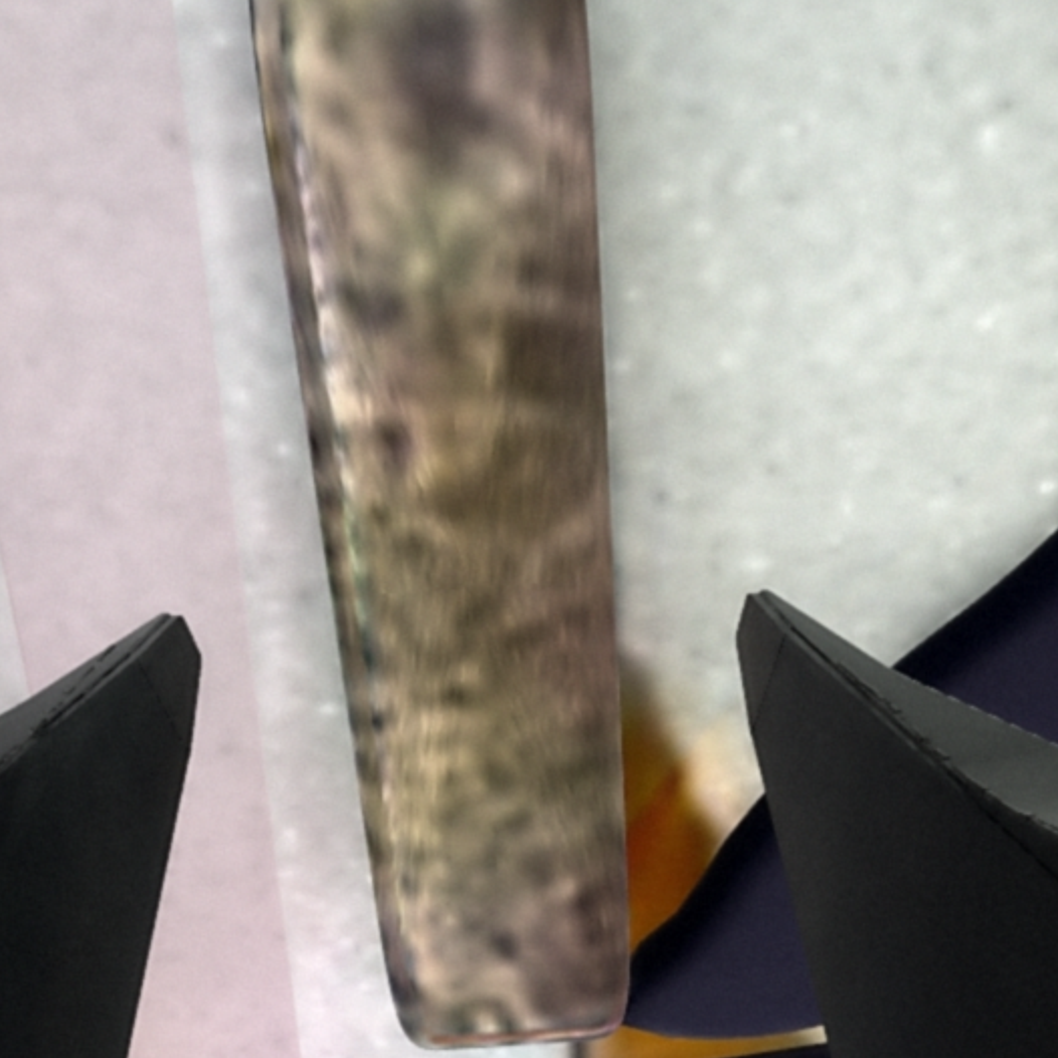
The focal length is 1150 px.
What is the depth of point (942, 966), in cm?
9.2
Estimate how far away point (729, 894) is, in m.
0.261
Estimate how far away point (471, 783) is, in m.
0.213
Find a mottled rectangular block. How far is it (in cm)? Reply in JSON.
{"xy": [469, 33], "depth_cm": 16.6}
